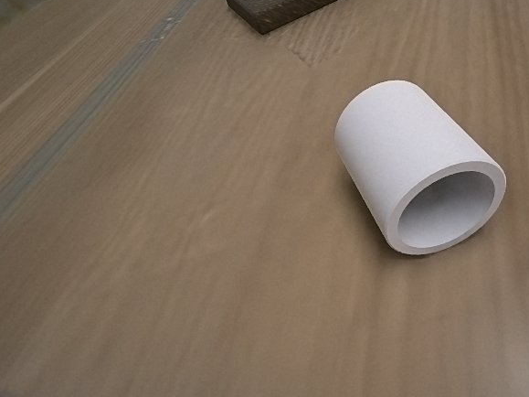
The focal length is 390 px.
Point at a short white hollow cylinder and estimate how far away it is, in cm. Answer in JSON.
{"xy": [407, 153], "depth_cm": 9.5}
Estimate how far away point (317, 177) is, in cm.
14.6
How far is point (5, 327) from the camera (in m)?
0.137
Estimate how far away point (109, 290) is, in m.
0.136
